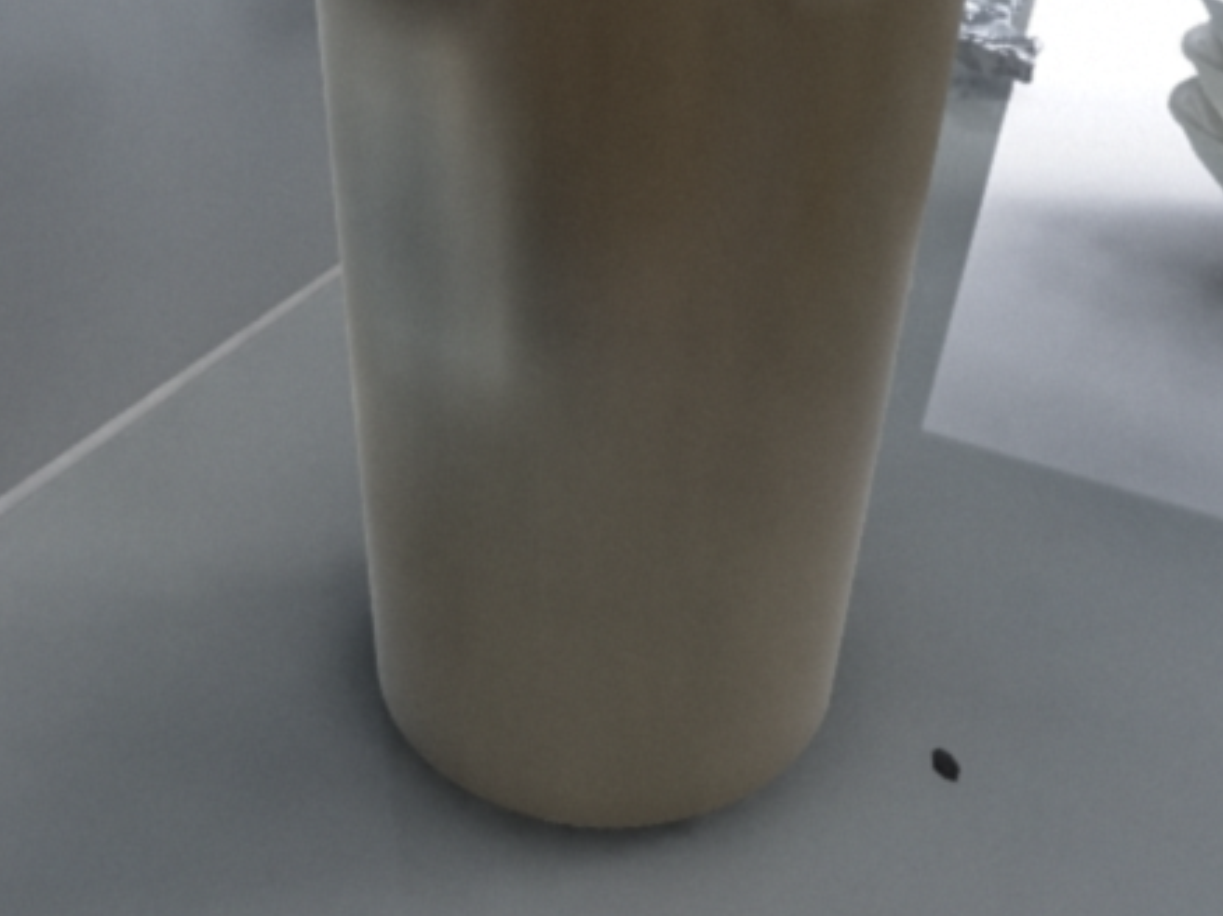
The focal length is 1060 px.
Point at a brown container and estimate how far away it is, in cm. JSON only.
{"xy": [607, 255], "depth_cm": 7.8}
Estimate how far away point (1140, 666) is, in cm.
13.6
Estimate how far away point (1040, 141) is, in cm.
34.3
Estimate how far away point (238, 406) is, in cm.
18.8
